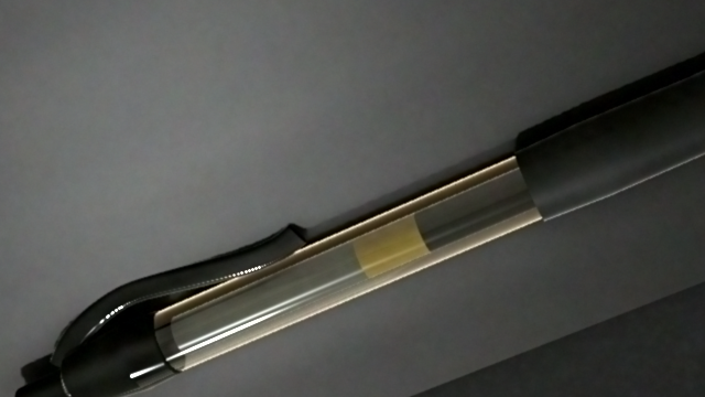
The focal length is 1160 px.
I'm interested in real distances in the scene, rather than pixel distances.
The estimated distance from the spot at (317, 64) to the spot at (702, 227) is 7 cm.
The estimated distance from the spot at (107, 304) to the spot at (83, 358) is 1 cm.
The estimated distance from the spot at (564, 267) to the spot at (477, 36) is 4 cm.
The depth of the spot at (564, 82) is 16 cm.
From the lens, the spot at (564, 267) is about 18 cm away.
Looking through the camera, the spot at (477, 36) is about 16 cm away.
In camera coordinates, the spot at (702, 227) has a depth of 18 cm.
